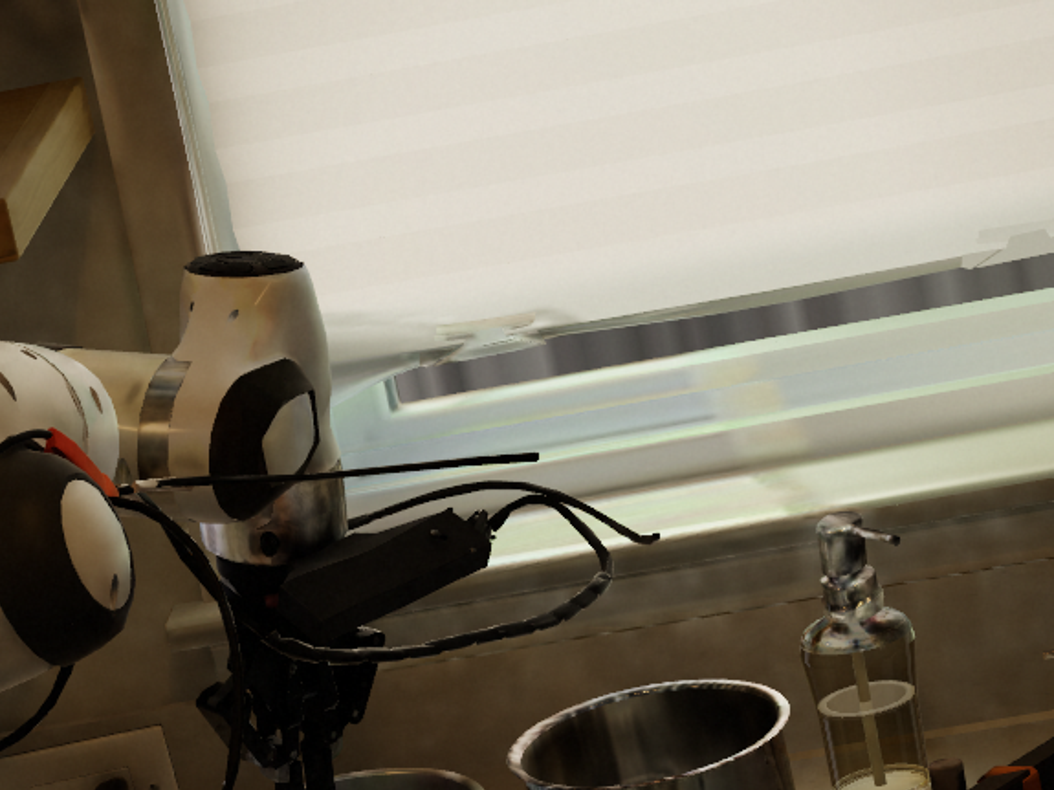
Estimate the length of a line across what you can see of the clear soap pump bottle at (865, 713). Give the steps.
Real size ≈ 6.3 cm
Opposite edges: (819, 721), (919, 706)
Size in the image = √((919 − 819)² + (721 − 706)²) = 101 px
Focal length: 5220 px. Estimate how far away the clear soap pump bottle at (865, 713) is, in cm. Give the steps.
Depth = focal length × real size ÷ size in the image = 5220 × 6.3 ÷ 101 = 325.6 cm
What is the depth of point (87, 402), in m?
2.73
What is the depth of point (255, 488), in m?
2.95
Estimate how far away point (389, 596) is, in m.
3.03
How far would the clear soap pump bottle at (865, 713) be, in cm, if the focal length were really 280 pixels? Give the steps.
Depth = focal length × real size ÷ size in the image = 280 × 6.3 ÷ 101 = 17.5 cm
